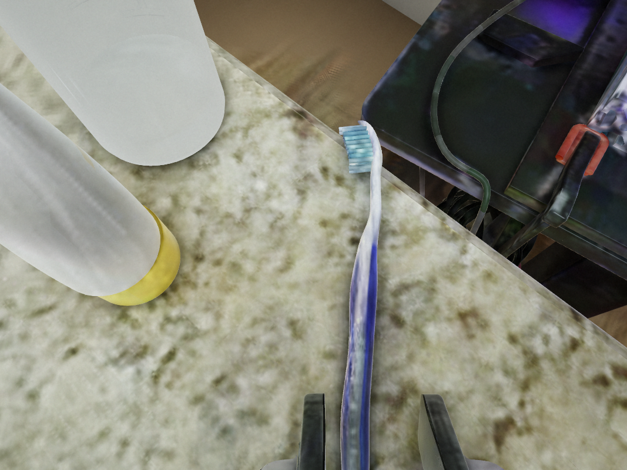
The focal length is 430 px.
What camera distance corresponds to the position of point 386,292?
0.181 metres

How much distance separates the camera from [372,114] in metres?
0.353

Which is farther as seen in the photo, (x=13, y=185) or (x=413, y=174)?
(x=413, y=174)

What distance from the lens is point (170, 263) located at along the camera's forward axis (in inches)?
6.96

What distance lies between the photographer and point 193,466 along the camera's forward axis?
0.159 m

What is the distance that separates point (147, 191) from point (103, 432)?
0.331ft

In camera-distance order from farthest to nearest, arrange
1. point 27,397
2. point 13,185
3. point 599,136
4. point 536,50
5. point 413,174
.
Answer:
point 413,174, point 536,50, point 599,136, point 27,397, point 13,185

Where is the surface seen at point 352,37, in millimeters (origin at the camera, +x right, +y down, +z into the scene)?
(132, -652, 1424)

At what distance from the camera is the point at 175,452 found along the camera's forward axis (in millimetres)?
161

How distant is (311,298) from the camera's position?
0.181 metres

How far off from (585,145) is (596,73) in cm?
8.8

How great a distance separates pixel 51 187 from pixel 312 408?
0.317 ft

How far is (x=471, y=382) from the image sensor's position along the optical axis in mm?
166

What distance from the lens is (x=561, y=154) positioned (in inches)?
12.23

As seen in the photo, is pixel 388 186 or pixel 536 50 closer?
pixel 388 186

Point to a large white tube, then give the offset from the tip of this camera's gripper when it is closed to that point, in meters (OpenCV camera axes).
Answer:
(63, 214), offset (-0.081, -0.068, -0.044)

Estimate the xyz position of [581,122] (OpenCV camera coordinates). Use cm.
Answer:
(21.1, -8.8, 32.9)

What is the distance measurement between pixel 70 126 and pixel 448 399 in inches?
8.40
